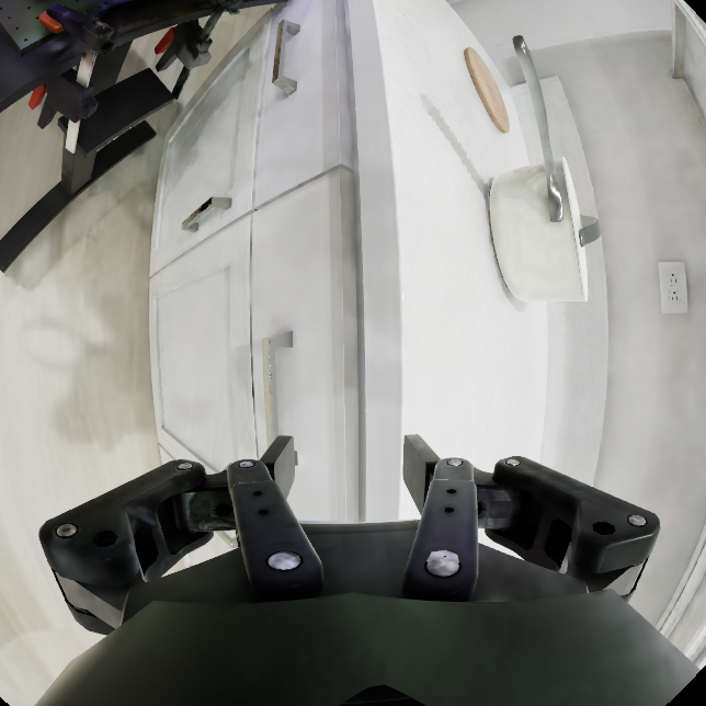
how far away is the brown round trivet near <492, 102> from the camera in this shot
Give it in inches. 17.6
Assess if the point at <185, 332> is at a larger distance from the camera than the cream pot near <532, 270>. yes
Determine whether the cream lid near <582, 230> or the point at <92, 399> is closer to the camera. cream lid near <582, 230>
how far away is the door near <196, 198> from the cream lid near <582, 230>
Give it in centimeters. 65.2
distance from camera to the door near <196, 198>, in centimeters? 56.4
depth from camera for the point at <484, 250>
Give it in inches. 14.5
